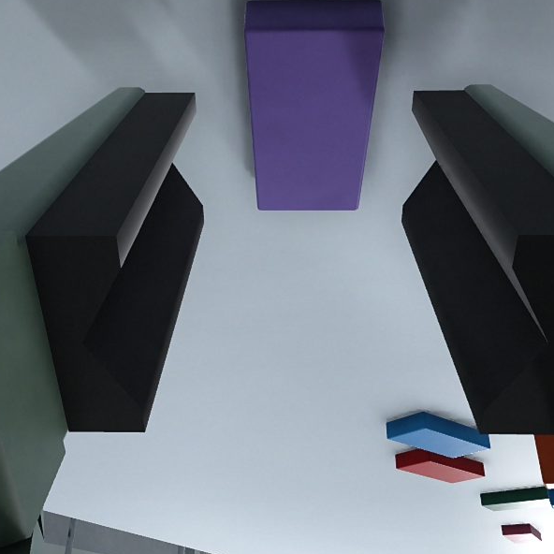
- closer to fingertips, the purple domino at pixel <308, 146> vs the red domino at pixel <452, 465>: purple domino
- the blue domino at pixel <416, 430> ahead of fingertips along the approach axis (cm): 9.7
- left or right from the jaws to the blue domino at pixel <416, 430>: right
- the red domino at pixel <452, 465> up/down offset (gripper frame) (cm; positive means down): 19.4
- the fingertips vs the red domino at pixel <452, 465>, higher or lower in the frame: higher
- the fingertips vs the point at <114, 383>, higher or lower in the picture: higher
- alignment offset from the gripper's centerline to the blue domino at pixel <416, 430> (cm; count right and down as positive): [5.0, 14.5]
